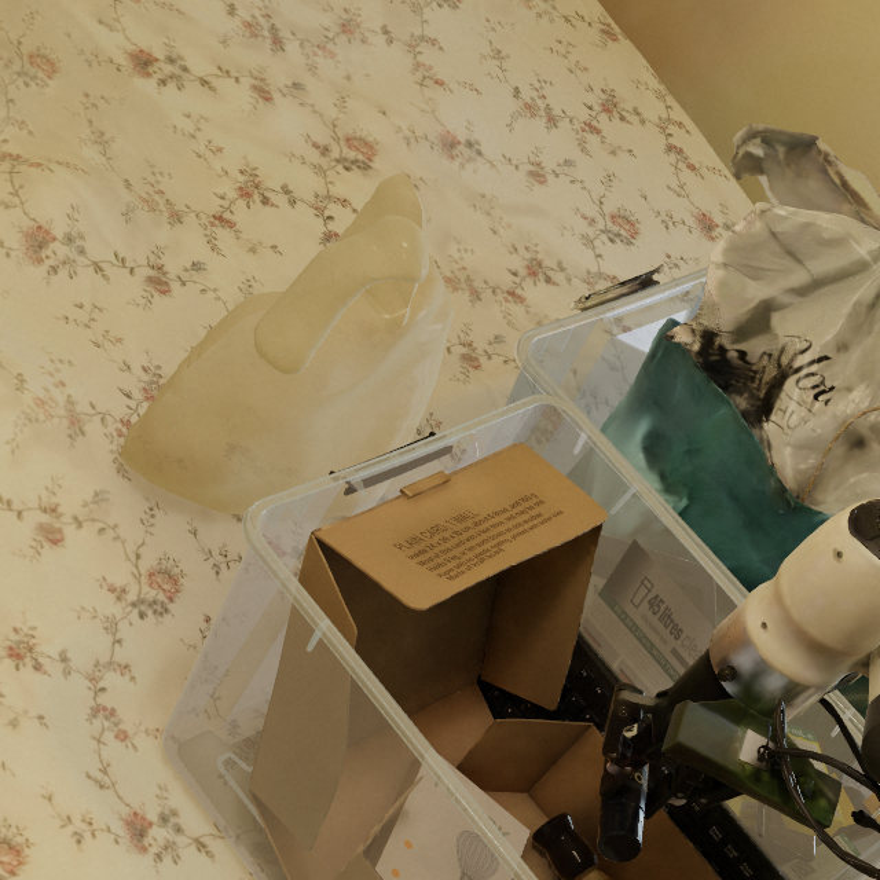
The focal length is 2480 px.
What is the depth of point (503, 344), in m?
2.468
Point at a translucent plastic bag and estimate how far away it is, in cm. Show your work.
Location: (261, 366)
Edges: (179, 496), (439, 274)
Apparent size = √((439 - 179)² + (496 - 274)²) = 342 px
Real size ≈ 28.3 cm
Depth = focal length · real size / apparent size = 2480 · 28.3 / 342 = 205.2 cm
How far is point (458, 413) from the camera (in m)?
2.374
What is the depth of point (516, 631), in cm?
207.7
